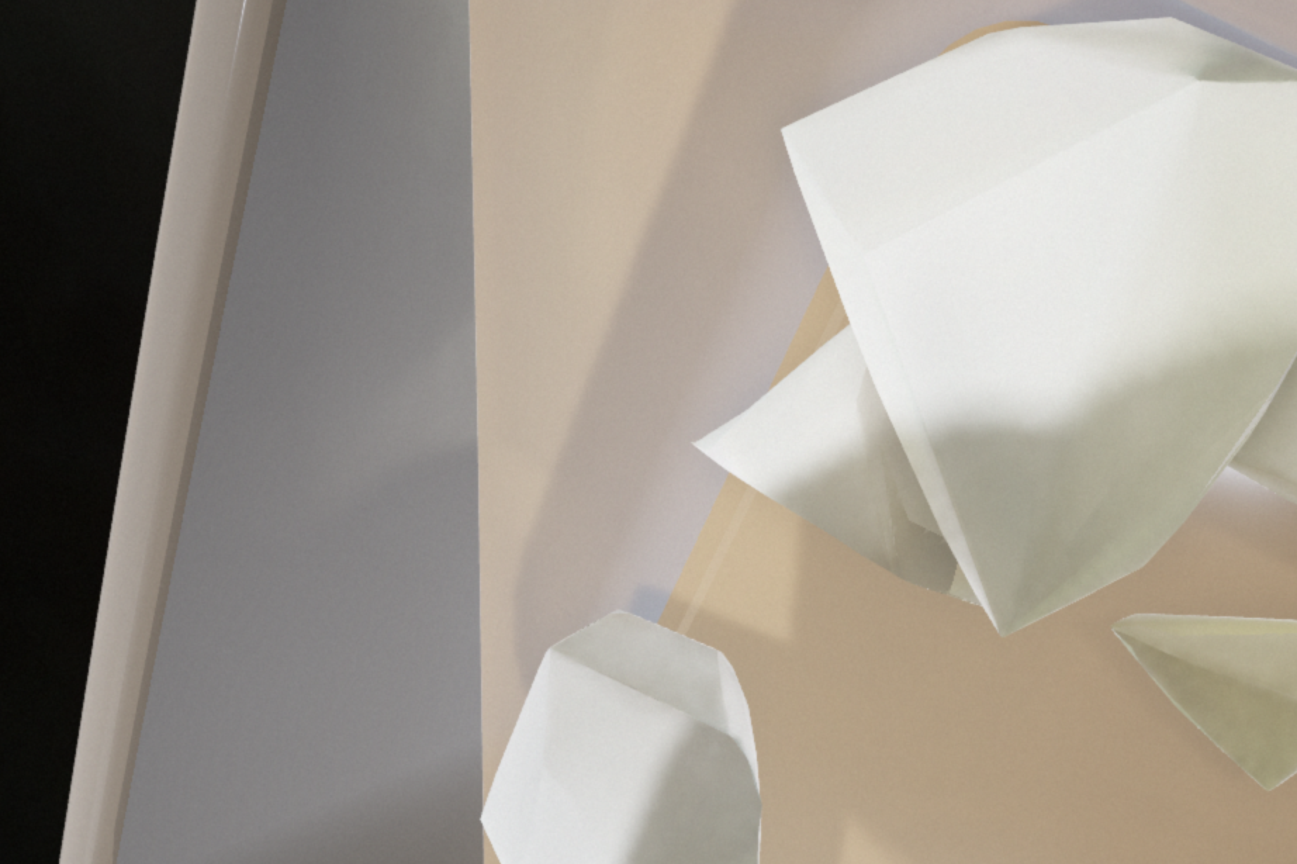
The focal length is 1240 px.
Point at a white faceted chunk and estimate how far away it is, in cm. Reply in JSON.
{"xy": [1168, 180], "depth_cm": 7.8}
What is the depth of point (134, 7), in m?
0.114
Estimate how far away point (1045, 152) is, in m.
0.081
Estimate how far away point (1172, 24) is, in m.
0.087
